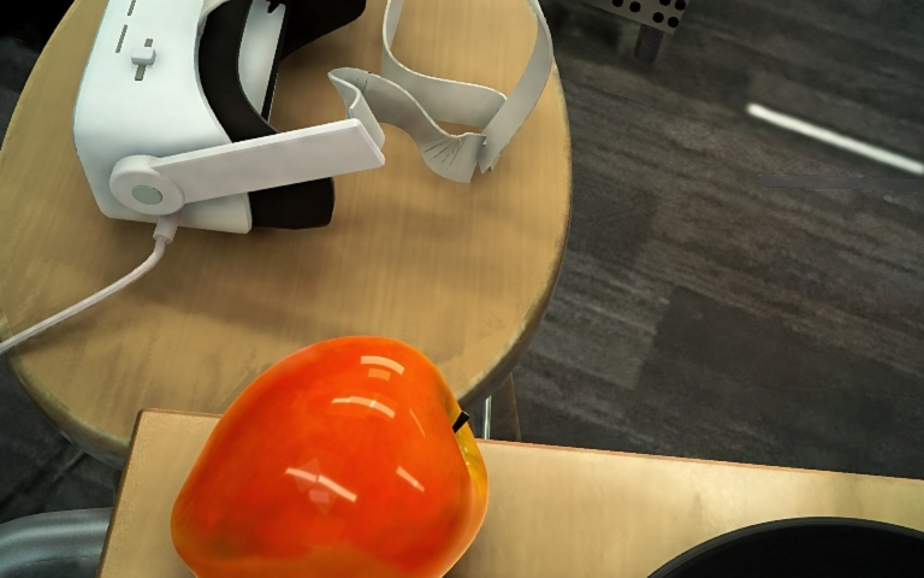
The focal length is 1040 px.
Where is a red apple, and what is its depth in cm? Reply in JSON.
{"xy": [321, 429], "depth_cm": 26.5}
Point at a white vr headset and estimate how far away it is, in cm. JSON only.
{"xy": [195, 71], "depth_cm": 46.8}
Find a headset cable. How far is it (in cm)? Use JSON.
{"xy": [160, 235], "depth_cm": 48.1}
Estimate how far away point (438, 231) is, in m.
0.53
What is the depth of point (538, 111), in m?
0.58
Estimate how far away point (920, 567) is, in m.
0.28
